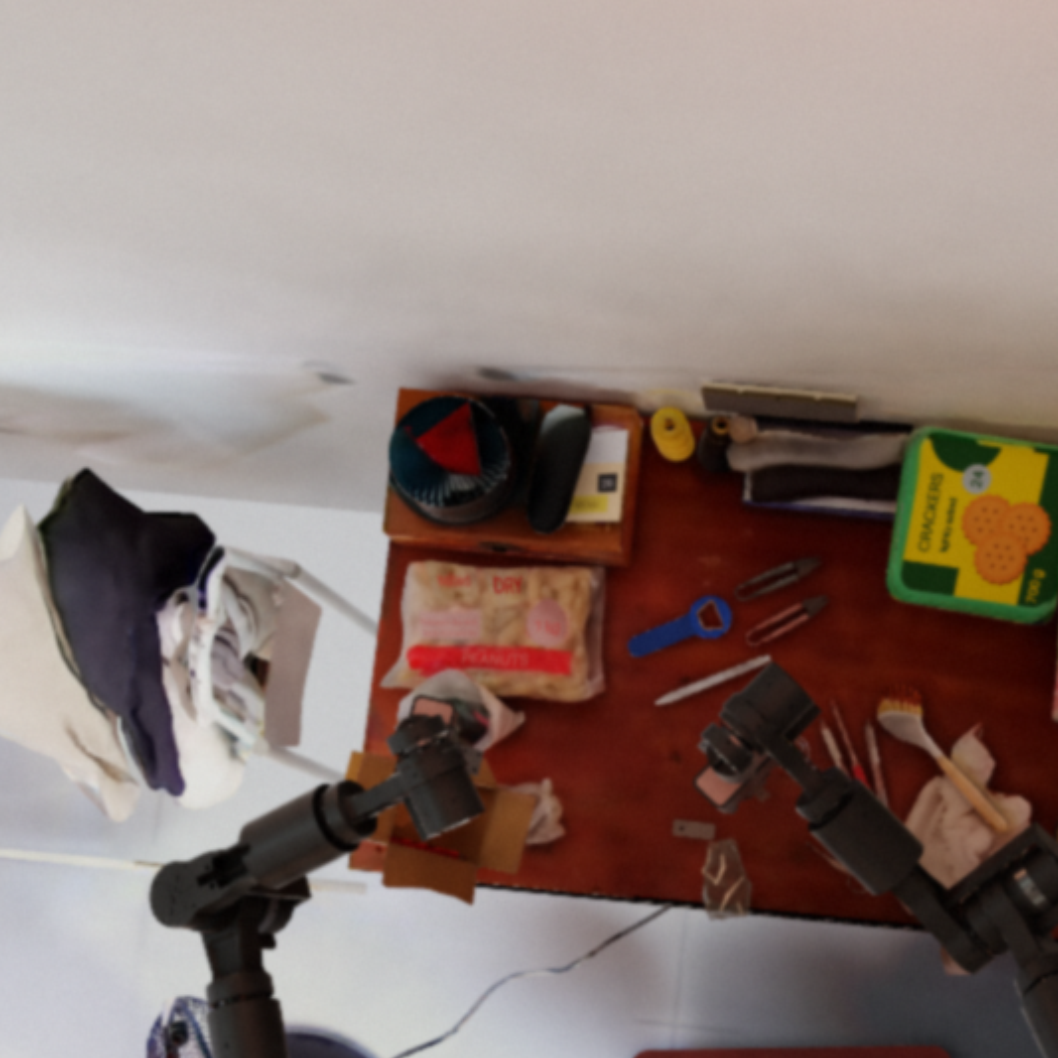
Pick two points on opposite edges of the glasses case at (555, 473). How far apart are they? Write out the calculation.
True span: about 15.0 cm
Endpoints: (541, 533), (573, 404)
Apparent span = sqrt((573 - 541)^2 + (533 - 404)^2) = 133 px
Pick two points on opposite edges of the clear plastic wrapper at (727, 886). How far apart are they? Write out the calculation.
True span: about 8.9 cm
Endpoints: (727, 840), (727, 919)
Apparent span = 919 - 840 = 79 px
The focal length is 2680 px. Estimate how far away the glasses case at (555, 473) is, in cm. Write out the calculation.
Depth = focal length * true span / apparent span = 2680 * 15.0 / 133 = 302.3 cm
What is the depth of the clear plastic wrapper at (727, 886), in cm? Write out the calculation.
Depth = focal length * true span / apparent span = 2680 * 8.9 / 79 = 301.9 cm
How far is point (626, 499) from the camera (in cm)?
302.2
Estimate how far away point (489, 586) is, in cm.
303.5
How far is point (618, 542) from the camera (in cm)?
301.4
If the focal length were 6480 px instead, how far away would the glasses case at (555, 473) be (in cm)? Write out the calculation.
Depth = focal length * true span / apparent span = 6480 * 15.0 / 133 = 730.8 cm
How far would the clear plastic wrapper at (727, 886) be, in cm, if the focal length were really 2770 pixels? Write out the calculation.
Depth = focal length * true span / apparent span = 2770 * 8.9 / 79 = 312.1 cm
